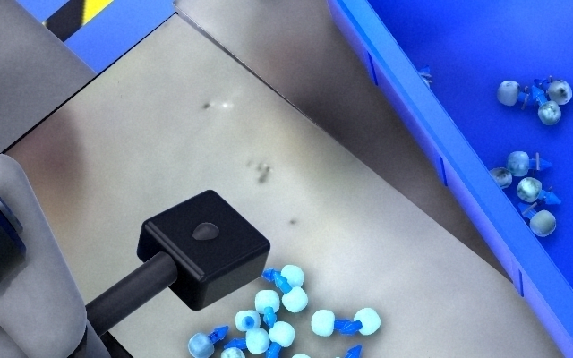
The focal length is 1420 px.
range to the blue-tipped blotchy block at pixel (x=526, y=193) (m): 0.74
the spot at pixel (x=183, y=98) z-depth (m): 0.81
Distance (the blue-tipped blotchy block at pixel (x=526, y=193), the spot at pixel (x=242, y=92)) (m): 0.17
